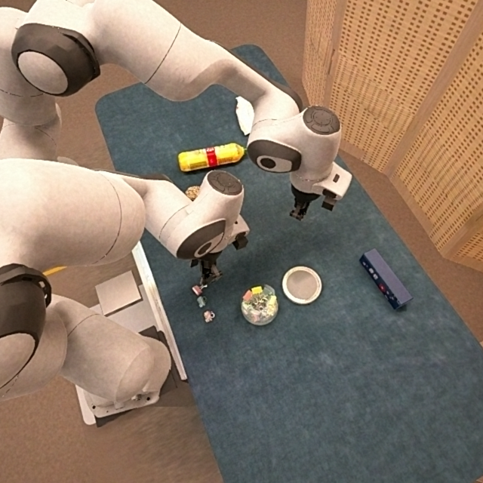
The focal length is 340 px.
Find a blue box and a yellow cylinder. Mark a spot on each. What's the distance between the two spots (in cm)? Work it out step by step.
Blue box: pixel (371, 259), depth ≈ 92.8 cm
Yellow cylinder: pixel (191, 158), depth ≈ 110.2 cm
Difference in the image plane ≈ 60.0 cm
Depth difference = 110.2 - 92.8 = 17.4 cm
Distance = √(difference in the image plane² + depth difference²) = √(60.0² + 17.4²) = 62.5 cm
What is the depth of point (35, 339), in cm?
28.0
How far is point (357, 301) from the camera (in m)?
0.932
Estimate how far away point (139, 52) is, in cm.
51.0
